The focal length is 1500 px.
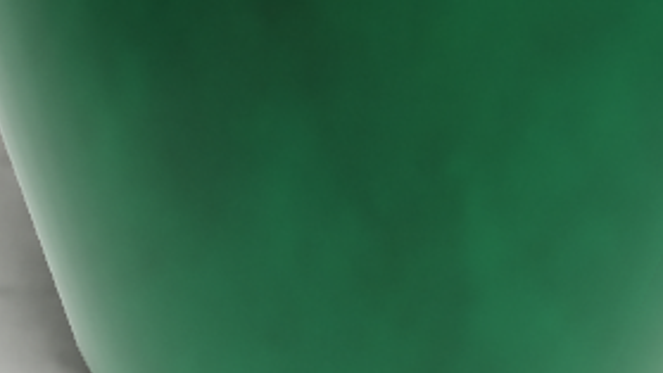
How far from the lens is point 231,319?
8.8 cm

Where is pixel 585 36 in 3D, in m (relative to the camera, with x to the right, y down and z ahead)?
(0.011, -0.007, 0.068)

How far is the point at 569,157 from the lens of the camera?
0.074 metres

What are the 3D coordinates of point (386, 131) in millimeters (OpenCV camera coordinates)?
(3, -3, 72)

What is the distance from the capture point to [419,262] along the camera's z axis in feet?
0.263

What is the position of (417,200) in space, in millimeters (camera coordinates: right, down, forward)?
(4, 1, 76)

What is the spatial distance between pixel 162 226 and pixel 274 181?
0.010 m

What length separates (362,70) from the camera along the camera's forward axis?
0.070 metres

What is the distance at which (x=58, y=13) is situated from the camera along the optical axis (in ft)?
0.247

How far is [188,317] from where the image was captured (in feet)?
0.295

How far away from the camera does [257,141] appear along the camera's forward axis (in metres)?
0.075

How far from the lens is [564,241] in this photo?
0.261 ft

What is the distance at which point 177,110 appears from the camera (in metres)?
0.076
